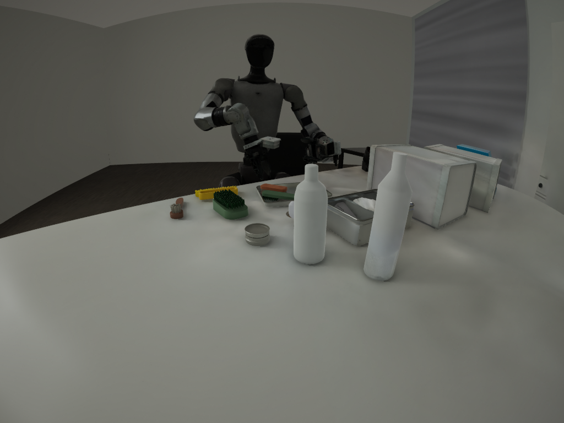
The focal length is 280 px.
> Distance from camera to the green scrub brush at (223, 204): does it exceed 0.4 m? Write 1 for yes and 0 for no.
1
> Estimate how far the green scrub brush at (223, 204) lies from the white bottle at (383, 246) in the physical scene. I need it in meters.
0.433 m
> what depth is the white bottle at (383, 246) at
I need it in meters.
0.451 m
